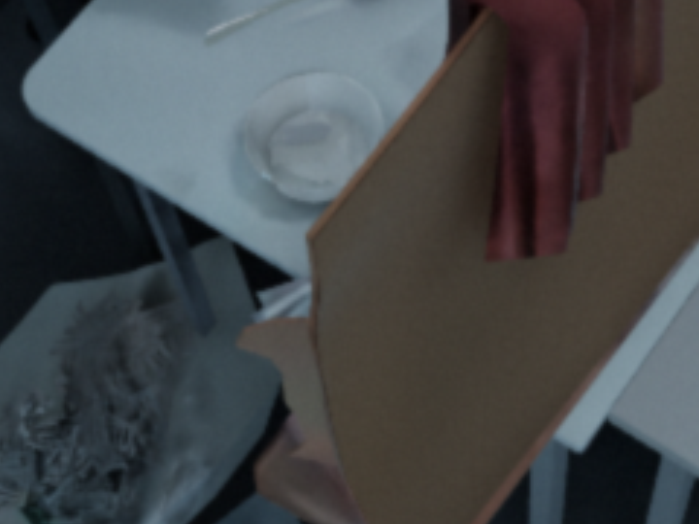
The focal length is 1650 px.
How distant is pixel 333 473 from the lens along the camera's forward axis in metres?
1.327

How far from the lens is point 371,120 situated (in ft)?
4.733

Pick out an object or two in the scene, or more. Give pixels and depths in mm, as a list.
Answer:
- dark red curved strips (575, 56): 814 mm
- white round tub (295, 100): 1467 mm

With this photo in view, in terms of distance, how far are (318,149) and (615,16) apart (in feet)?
2.038

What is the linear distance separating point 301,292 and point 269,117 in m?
0.170

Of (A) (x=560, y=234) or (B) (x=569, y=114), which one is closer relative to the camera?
(B) (x=569, y=114)

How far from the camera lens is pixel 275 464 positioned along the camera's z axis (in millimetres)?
1336

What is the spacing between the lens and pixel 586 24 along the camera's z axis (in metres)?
0.824

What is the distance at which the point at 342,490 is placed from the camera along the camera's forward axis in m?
1.320

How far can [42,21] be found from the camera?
1.722 m

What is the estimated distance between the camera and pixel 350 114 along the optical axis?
146.8cm

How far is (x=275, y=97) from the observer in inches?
57.26

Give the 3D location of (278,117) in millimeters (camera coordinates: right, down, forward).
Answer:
(-64, -129, 1468)

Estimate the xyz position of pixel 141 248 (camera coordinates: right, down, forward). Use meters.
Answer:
(-0.279, -0.017, 2.199)

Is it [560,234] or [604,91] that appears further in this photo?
[560,234]

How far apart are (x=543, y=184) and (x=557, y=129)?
0.050 m

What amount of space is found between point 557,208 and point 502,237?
0.131 feet
